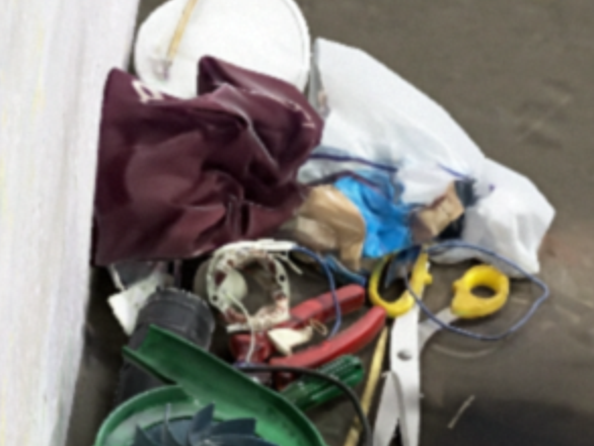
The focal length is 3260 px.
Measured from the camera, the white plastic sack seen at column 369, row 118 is 9.2 feet away.
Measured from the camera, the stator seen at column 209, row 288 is 8.7 feet away.
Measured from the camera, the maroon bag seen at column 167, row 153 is 8.7 feet away.
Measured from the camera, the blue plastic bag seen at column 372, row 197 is 9.1 feet away.
